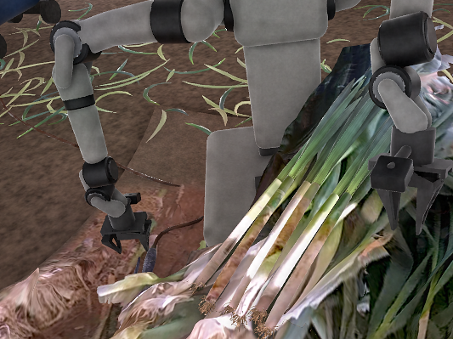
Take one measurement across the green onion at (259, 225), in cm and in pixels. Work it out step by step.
True size ~ 53.3 cm
Edge pixels: (200, 312), (361, 80)
Apparent size = sqrt((361 - 200)**2 + (312 - 80)**2) = 282 px
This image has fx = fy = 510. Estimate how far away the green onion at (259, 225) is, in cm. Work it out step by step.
Depth = focal length * true size / apparent size = 510 * 53.3 / 282 = 96.4 cm
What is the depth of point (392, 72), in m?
0.643
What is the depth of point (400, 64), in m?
0.648
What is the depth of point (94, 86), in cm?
230.7
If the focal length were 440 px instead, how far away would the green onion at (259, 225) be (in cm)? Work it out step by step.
Depth = focal length * true size / apparent size = 440 * 53.3 / 282 = 83.2 cm
